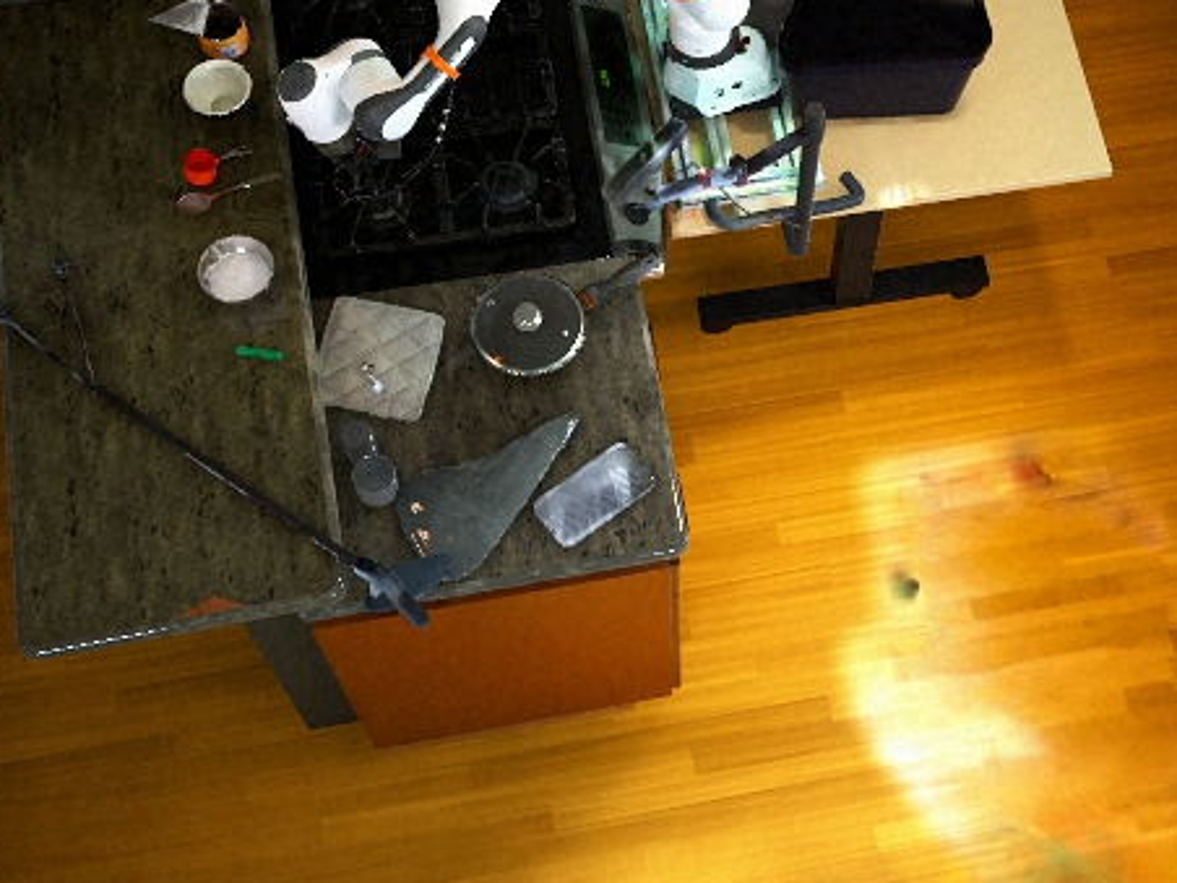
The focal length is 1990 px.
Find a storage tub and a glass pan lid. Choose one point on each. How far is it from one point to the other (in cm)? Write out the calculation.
Storage tub: pixel (837, 92), depth ≈ 372.8 cm
Glass pan lid: pixel (537, 311), depth ≈ 340.3 cm
Offset in the image plane ≈ 66.3 cm
Depth offset = 372.8 - 340.3 = 32.5 cm
Total distance = √(offset in the image plane² + depth offset²) = √(66.3² + 32.5²) = 73.8 cm
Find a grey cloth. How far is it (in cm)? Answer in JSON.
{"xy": [443, 501], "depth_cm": 330.5}
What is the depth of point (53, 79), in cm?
344.2
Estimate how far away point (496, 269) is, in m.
3.53
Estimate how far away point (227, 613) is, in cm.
304.9
